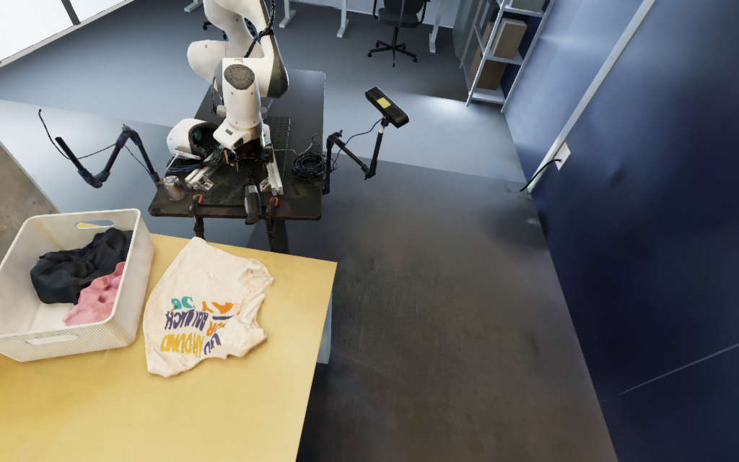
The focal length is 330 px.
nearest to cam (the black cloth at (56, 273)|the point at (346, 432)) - The black cloth at (56, 273)
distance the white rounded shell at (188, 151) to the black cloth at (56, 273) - 54 centimeters
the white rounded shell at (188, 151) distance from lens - 120 centimeters
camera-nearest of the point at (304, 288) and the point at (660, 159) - The point at (304, 288)
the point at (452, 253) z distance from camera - 230 centimeters
